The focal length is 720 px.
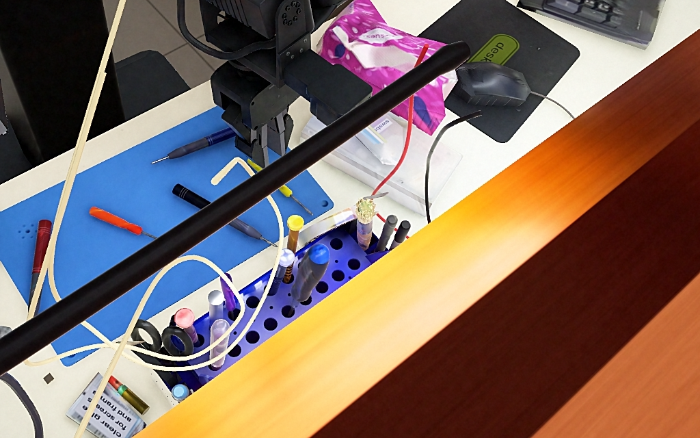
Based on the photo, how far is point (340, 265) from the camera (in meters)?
0.694

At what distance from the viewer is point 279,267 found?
24.15 inches

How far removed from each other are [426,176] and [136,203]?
0.319 metres

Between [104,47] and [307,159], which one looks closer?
[307,159]

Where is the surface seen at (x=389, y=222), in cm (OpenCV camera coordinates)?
(3.4, 0.3, 61.9)

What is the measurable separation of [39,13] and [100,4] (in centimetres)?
8.7

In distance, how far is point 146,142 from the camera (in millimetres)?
825

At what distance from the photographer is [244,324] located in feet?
2.134

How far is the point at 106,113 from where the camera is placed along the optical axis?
1163 mm

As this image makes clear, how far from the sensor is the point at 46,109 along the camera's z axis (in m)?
1.063

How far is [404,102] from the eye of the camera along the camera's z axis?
84.6 cm

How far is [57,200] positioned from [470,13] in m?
0.603

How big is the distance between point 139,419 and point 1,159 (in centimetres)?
87.5

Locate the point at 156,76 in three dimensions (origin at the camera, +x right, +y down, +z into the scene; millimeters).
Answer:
(-407, -298, 1500)

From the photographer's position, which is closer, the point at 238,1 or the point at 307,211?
the point at 238,1

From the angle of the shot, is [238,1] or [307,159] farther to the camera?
[238,1]

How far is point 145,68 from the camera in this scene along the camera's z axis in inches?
59.27

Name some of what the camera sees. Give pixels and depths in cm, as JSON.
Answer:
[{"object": "silver cylinder", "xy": [216, 296], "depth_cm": 56.8}, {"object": "paint brush", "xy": [365, 223], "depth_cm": 60.1}, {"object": "black computer mouse", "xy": [478, 84], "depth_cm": 90.8}]
